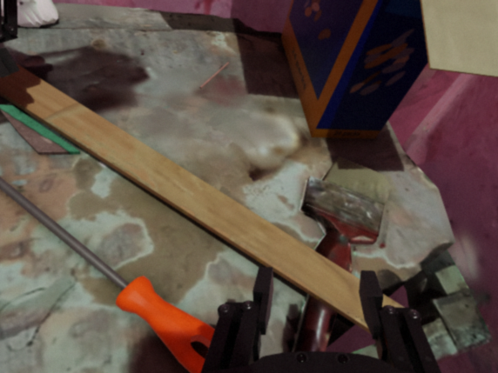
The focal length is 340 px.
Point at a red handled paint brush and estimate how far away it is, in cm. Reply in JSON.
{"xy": [353, 222], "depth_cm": 35.7}
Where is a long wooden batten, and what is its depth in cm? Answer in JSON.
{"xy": [211, 212], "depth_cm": 31.0}
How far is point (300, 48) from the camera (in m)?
0.470
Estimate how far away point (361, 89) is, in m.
0.387
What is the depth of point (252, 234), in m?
0.309
